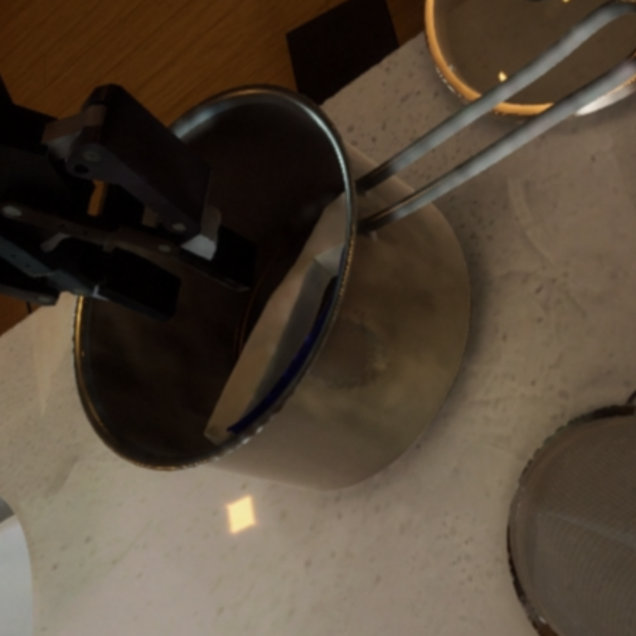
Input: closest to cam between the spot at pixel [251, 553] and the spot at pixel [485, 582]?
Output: spot at pixel [485, 582]
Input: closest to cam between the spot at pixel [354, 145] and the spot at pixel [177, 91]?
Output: spot at pixel [354, 145]
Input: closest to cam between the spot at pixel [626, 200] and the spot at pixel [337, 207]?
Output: spot at pixel [626, 200]
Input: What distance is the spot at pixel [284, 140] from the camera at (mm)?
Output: 471
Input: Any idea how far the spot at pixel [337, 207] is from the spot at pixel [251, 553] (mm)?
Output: 180
